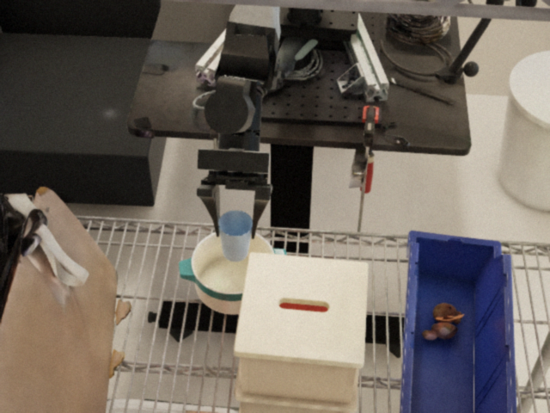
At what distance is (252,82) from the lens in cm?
113.0

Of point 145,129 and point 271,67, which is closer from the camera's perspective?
point 271,67

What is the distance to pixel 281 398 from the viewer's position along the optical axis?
1.06m

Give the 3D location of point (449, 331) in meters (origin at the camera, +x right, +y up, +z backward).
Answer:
(0.251, -0.180, -1.246)

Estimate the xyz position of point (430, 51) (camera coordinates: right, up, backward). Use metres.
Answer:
(0.301, 0.301, -1.680)

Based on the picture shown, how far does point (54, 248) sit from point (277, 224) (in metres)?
0.72

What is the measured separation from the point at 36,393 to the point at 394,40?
100.5cm

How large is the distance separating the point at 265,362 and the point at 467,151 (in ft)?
2.15

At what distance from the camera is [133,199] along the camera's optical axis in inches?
93.50

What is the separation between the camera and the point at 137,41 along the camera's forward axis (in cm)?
257.1

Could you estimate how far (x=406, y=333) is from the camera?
1.11 metres

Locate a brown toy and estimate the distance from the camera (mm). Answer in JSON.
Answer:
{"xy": [449, 313], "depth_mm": 1265}

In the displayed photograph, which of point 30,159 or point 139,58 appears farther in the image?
point 139,58

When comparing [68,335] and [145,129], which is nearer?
[68,335]

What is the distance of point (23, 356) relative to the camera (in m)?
1.04

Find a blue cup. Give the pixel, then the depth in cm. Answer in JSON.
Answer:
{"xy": [238, 234], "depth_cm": 128.3}

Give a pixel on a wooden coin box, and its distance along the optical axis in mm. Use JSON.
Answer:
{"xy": [285, 317], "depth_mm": 1021}

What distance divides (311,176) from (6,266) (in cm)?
73.0

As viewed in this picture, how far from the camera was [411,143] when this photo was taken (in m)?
1.50

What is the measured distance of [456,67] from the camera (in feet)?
5.20
